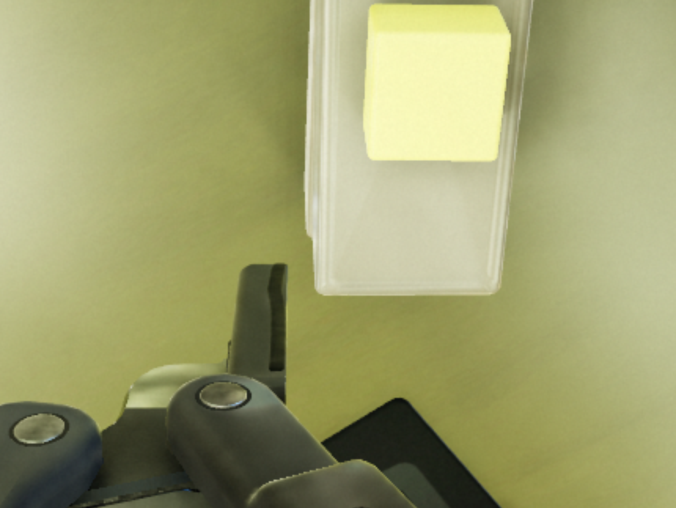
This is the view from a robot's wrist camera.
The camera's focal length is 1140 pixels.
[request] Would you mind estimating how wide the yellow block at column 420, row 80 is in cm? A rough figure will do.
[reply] 3 cm
